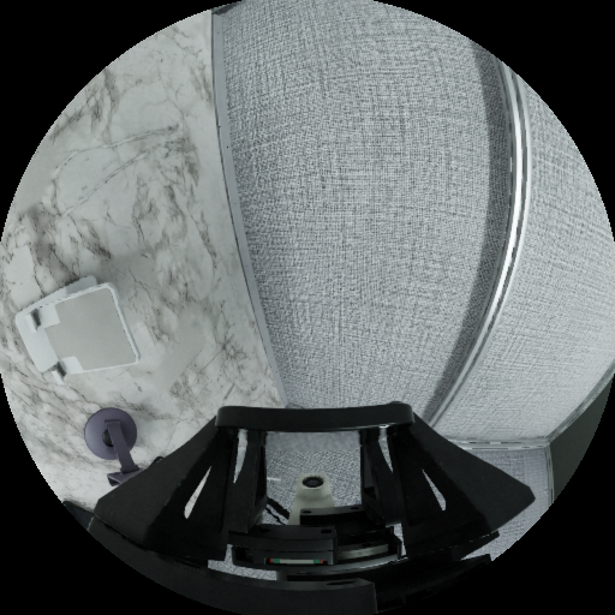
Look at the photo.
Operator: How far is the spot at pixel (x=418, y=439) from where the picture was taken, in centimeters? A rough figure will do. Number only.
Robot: 6
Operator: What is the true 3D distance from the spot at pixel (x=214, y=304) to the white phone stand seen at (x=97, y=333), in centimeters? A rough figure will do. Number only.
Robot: 25
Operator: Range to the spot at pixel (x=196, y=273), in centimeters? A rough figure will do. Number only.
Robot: 30
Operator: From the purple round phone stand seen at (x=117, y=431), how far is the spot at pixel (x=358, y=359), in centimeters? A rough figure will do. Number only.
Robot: 49
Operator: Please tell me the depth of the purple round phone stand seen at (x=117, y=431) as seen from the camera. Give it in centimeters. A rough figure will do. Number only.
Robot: 16
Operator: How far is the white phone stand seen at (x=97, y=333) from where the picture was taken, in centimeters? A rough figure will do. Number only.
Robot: 10
